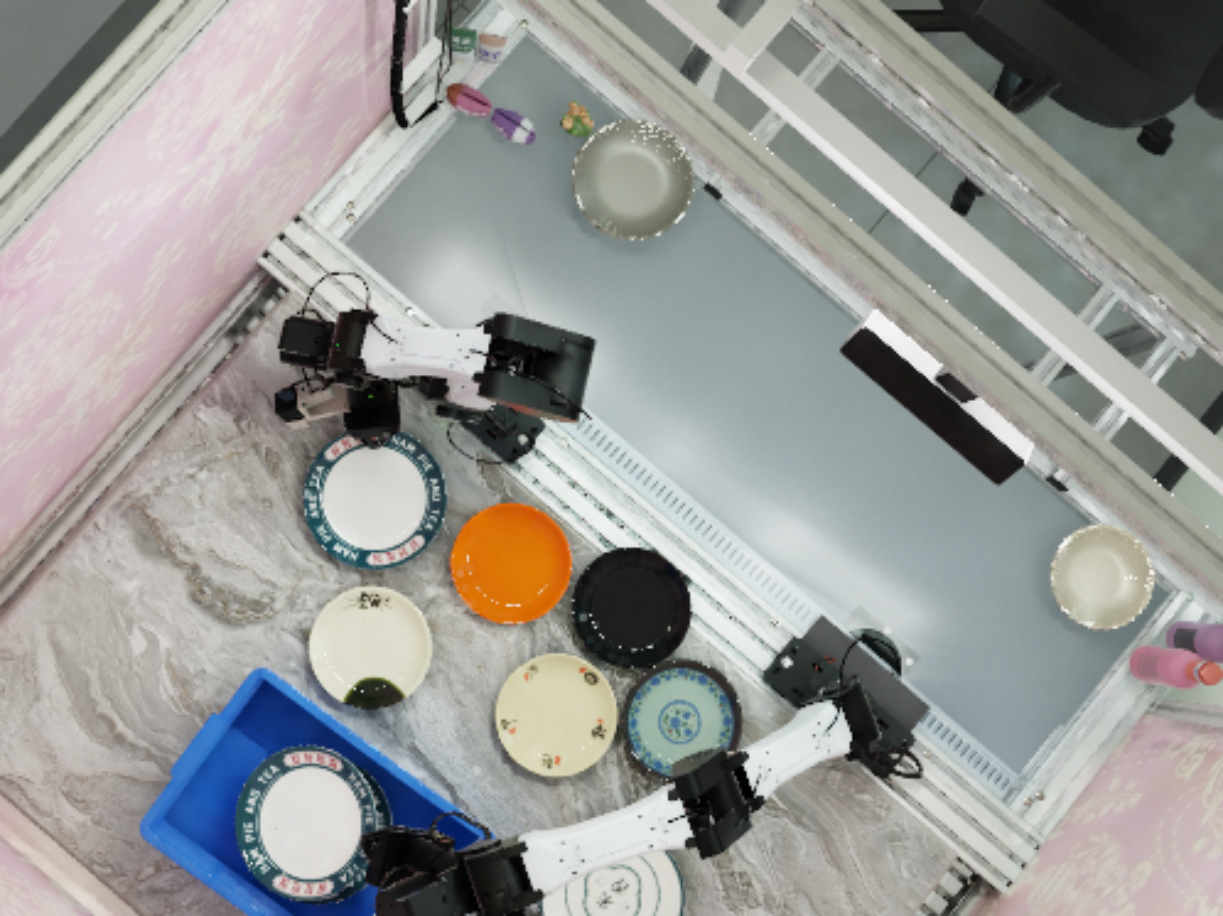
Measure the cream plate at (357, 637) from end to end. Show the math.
True size ≈ 15.0 cm
Opposite edges: (370, 586), (370, 709)
Size in pixels = 709 - 586 = 123 px
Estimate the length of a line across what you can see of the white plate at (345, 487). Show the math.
True size ≈ 18.0 cm
Opposite edges: (302, 500), (446, 500)
Size in pixels = 446 - 302 = 144 px
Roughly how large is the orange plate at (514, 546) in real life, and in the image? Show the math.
True size ≈ 15.3 cm
Opposite edges: (449, 563), (571, 563)
Size in pixels = 571 - 449 = 122 px
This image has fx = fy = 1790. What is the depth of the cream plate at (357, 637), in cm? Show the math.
Depth = focal length * true size / size in pixels = 1790 * 15.0 / 123 = 218.3 cm
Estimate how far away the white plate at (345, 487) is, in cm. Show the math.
Depth = focal length * true size / size in pixels = 1790 * 18.0 / 144 = 223.8 cm
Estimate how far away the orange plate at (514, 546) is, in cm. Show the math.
Depth = focal length * true size / size in pixels = 1790 * 15.3 / 122 = 224.5 cm
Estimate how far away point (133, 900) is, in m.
2.179
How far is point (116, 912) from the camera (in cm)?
217.8
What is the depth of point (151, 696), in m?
2.204
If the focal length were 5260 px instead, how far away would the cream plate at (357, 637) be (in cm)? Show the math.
Depth = focal length * true size / size in pixels = 5260 * 15.0 / 123 = 641.5 cm
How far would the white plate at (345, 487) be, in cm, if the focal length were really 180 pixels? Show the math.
Depth = focal length * true size / size in pixels = 180 * 18.0 / 144 = 22.5 cm
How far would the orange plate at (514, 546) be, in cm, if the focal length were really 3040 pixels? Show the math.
Depth = focal length * true size / size in pixels = 3040 * 15.3 / 122 = 381.2 cm
